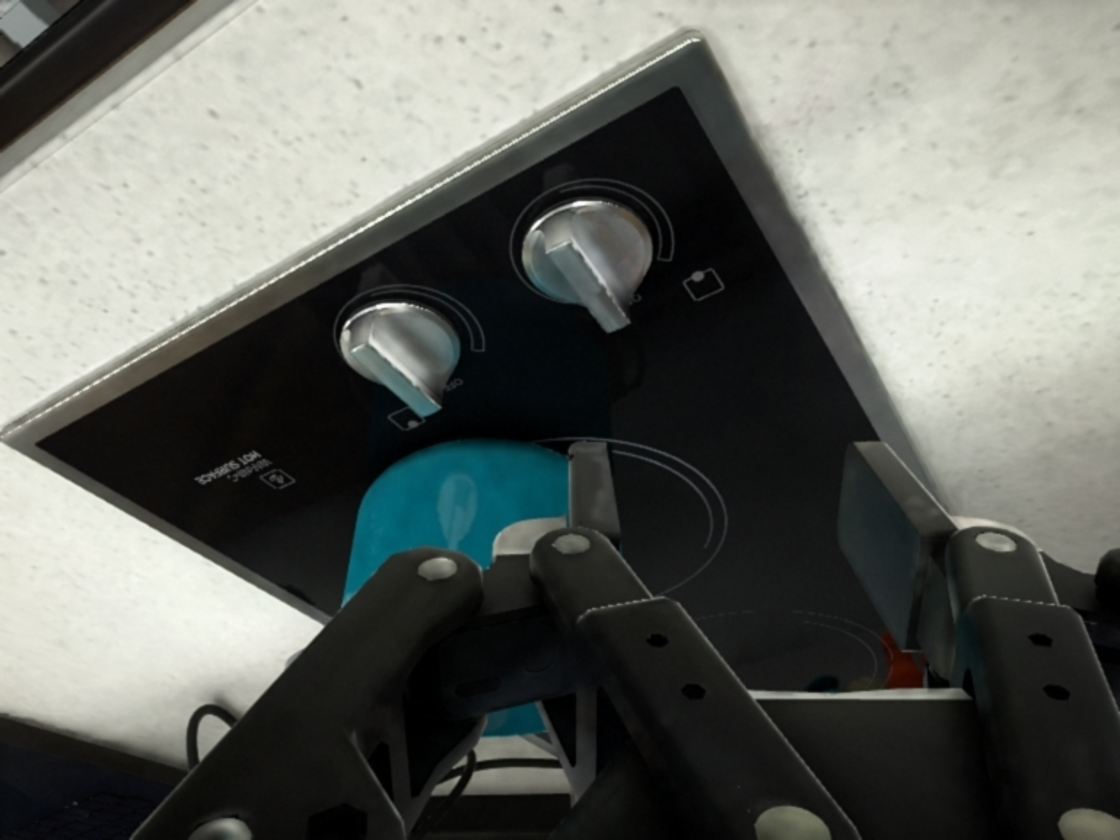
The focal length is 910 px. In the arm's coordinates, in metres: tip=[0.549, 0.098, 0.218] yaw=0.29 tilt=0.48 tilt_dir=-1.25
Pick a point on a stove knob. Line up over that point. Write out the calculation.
Stove knob: pixel (375, 347)
Where the gripper would land: (658, 125)
Gap right in the picture: about -0.088 m
Gap up in the picture: about -0.067 m
Picture right, in the arm's axes = (cos(yaw), sin(yaw)) = (cos(0.29), sin(0.29)) = (0.958, 0.286)
Picture up, in the arm's axes = (-sin(yaw), cos(yaw)) = (-0.286, 0.958)
Move = gap right * picture right + gap up * picture up = -0.088 * (0.958, 0.286) + (-0.067) * (-0.286, 0.958) = (-0.065, -0.089) m
New position = tip + move = (0.549, 0.098) + (-0.065, -0.089) = (0.484, 0.009) m
Distance to move = sqrt((-0.065)^2 + (-0.089)^2) = 0.110 m
Lined up before moving (within 0.02 m)? 0.110 >= 0.02, so no
